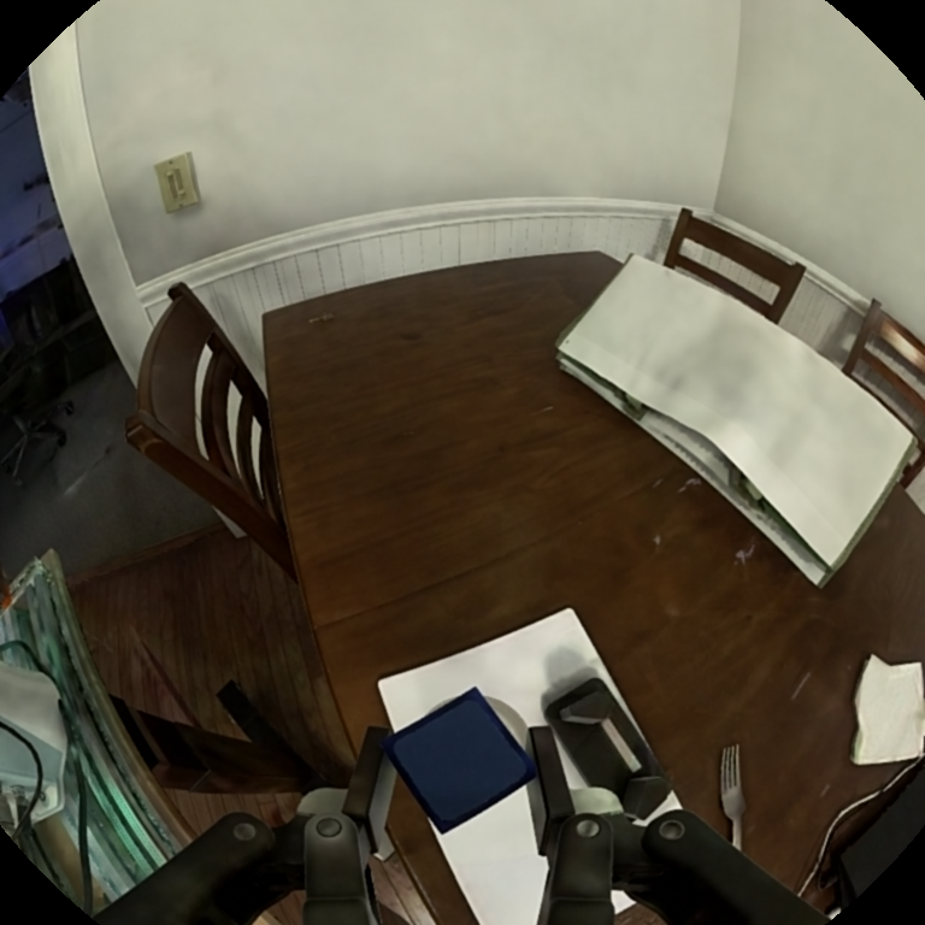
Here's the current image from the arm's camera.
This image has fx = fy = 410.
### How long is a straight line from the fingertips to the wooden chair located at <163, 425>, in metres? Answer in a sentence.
The distance from the fingertips to the wooden chair located at <163, 425> is 0.387m.

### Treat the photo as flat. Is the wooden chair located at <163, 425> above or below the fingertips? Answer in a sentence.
In the photo, the wooden chair located at <163, 425> is above the fingertips.

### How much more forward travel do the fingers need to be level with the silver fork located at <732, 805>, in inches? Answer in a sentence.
The forward offset of the silver fork located at <732, 805> from the gripper's fingertips along the tool axis is 3.7in.

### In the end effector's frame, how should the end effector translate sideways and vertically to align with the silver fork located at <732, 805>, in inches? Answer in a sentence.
To line the gripper up with the silver fork located at <732, 805> in its own frame, it should move 9.8in right and 9.2in down.

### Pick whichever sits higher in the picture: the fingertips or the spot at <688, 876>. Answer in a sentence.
The fingertips are higher in the picture.

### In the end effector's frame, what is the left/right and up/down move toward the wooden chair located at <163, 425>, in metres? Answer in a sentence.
The alignment correction needed for the wooden chair located at <163, 425> in the gripper's frame is 0.295m left and 0.109m up.

